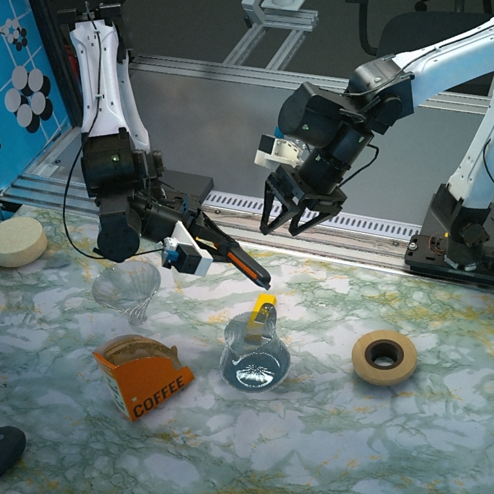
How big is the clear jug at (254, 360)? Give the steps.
True size ~ 12.2 cm
Opposite edges: (239, 313), (264, 391)
Size in the image = sqrt((264 - 239)**2 + (391 - 313)**2) = 82 px
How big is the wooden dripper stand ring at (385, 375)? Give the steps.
True size ~ 9.9 cm
Opposite edges: (352, 357), (416, 357)
Size in the image = 416 - 352 = 64 px
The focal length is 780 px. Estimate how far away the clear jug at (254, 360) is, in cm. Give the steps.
Depth = focal length * true size / size in the image = 780 * 12.2 / 82 = 116.0 cm
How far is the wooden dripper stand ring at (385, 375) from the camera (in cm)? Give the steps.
Depth = focal length * true size / size in the image = 780 * 9.9 / 64 = 120.7 cm
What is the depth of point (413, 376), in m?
1.199
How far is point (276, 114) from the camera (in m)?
1.744
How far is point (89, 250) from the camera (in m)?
1.442
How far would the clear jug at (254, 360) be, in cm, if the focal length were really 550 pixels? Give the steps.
Depth = focal length * true size / size in the image = 550 * 12.2 / 82 = 81.8 cm
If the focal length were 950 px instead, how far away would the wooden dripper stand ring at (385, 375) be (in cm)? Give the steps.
Depth = focal length * true size / size in the image = 950 * 9.9 / 64 = 147.0 cm
